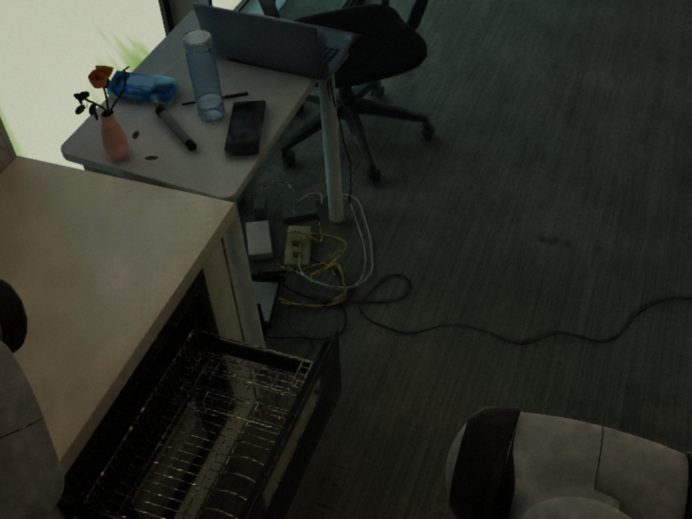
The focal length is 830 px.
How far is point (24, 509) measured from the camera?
2.781 feet

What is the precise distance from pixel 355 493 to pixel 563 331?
857mm

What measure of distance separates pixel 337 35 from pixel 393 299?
33.94 inches

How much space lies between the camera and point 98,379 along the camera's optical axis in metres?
1.581

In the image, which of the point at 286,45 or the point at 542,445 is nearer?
the point at 542,445

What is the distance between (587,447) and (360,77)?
231.4 centimetres

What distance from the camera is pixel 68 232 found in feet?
6.128

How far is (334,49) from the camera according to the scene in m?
2.429

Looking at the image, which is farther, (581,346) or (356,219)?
(356,219)

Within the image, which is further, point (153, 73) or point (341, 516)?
point (153, 73)

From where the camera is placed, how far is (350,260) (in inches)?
112.99

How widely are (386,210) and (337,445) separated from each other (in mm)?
996

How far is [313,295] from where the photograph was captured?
2.765 meters

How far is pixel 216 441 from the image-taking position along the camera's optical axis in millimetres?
2265

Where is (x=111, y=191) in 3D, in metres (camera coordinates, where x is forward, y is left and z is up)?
(1.960, 0.551, 0.160)

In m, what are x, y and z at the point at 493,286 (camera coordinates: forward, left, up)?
(2.755, -0.492, -0.092)

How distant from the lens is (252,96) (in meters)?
2.307
